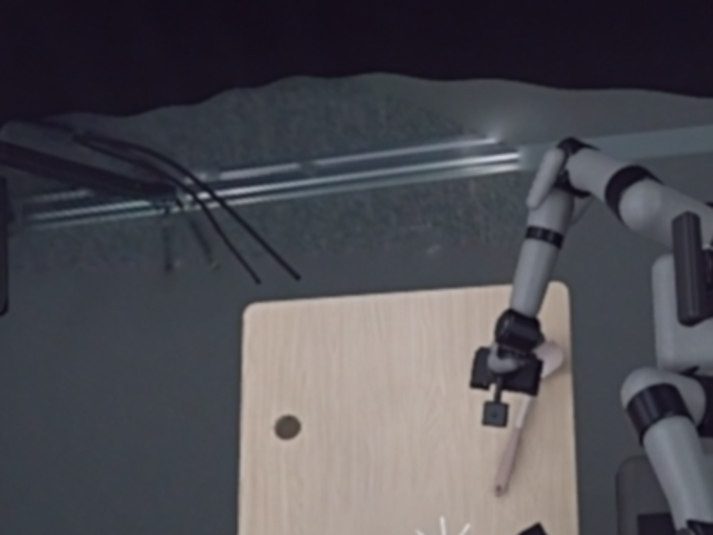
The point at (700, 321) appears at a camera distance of 12 feet.
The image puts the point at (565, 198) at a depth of 14 feet.
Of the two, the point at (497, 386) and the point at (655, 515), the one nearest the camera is the point at (497, 386).
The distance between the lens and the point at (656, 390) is 12 feet.
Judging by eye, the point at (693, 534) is 12 feet from the camera.
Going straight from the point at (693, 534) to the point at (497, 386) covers 2 feet.
